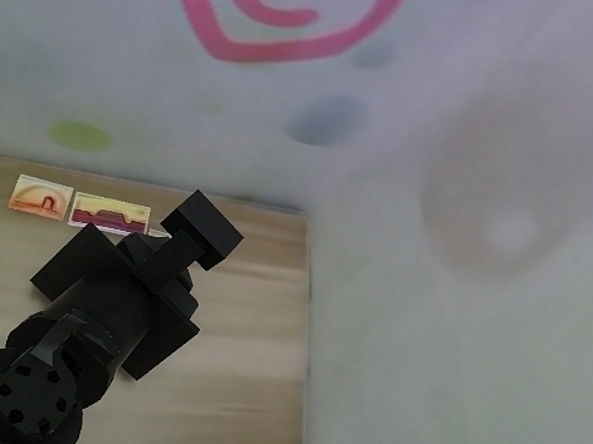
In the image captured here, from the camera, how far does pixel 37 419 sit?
24.0 centimetres

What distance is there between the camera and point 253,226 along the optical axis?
50.9 centimetres

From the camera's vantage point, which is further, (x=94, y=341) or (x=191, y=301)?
(x=191, y=301)

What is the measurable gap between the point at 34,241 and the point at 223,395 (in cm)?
19.3

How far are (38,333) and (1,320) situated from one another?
4.73 inches

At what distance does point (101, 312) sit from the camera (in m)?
0.319

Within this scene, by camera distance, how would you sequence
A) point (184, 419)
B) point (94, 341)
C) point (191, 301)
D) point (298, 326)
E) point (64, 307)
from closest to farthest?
point (94, 341) < point (64, 307) < point (191, 301) < point (184, 419) < point (298, 326)

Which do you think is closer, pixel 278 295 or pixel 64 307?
pixel 64 307

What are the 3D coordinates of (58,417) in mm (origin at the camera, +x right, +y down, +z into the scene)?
(-109, 89, 251)

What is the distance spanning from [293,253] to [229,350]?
11.1 cm

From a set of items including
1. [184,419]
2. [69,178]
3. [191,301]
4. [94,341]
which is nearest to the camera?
[94,341]

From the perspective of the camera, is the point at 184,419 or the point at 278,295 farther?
the point at 278,295

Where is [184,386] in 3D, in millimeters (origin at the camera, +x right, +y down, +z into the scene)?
(-90, 132, 433)

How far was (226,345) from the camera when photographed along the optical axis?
1.506 ft

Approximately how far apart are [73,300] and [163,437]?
0.505 feet

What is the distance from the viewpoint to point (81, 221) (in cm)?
44.5

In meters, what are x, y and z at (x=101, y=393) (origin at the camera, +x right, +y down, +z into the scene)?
(-0.111, 0.098, 0.311)

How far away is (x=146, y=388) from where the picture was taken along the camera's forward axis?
422 millimetres

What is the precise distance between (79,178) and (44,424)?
25.0 centimetres

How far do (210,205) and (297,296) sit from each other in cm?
19.2

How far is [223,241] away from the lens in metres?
0.331

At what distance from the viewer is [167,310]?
0.363 metres

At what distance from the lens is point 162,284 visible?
0.339 m
